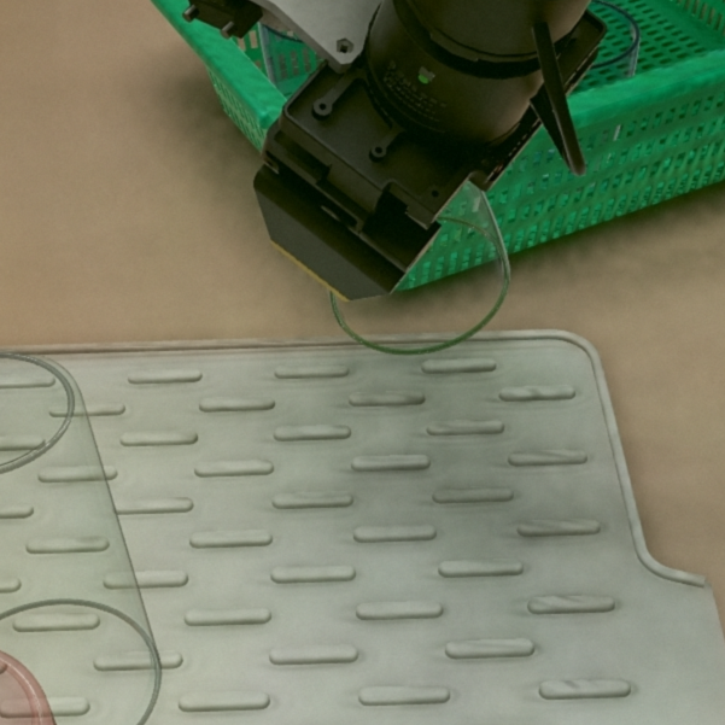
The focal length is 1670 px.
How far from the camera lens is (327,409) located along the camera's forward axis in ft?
2.436

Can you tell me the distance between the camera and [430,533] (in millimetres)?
680

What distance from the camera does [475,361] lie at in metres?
0.760

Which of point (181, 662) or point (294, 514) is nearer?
point (181, 662)

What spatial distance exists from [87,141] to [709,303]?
1.152ft

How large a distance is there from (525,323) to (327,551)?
0.171 meters

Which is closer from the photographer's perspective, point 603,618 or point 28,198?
point 603,618

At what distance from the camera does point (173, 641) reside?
64.4 cm

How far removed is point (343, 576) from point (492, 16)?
0.274 meters

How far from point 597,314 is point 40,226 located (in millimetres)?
288

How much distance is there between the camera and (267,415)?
2.429 feet

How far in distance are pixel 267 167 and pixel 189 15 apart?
58 mm

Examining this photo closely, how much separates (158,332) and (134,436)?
77 mm

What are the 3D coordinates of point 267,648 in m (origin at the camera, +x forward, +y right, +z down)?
(0.640, -0.036, 0.109)

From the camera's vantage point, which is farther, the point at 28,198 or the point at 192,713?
the point at 28,198

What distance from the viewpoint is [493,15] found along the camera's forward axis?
463mm

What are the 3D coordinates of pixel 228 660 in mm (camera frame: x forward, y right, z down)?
(636, -51, 113)

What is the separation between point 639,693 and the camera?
0.619 m

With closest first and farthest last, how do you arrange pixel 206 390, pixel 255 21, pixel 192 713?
pixel 255 21 → pixel 192 713 → pixel 206 390

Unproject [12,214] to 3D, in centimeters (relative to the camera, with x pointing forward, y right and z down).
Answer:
(86.7, -18.1, -7.7)

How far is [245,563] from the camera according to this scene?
674 mm

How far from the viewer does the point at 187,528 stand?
0.689 m

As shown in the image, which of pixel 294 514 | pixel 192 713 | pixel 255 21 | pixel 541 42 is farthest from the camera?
pixel 294 514
